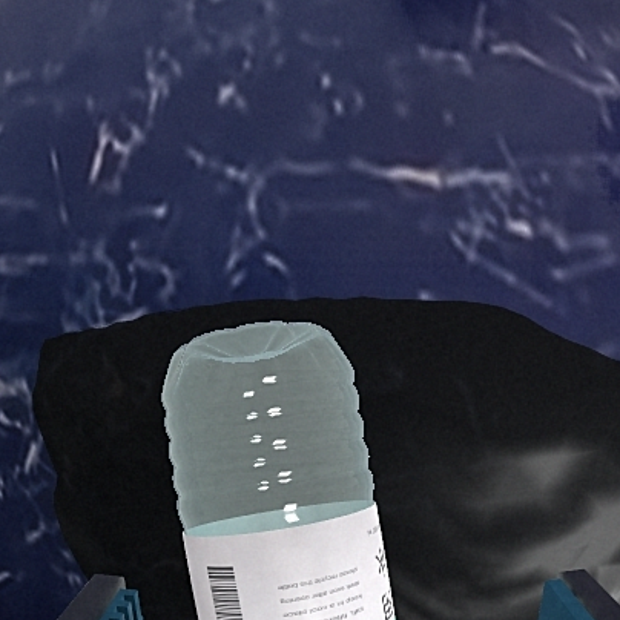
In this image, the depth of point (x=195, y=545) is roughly 0.148 meters.
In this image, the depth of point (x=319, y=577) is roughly 0.137 meters.
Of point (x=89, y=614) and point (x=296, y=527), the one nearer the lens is point (x=89, y=614).
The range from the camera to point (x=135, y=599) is 0.085 meters.
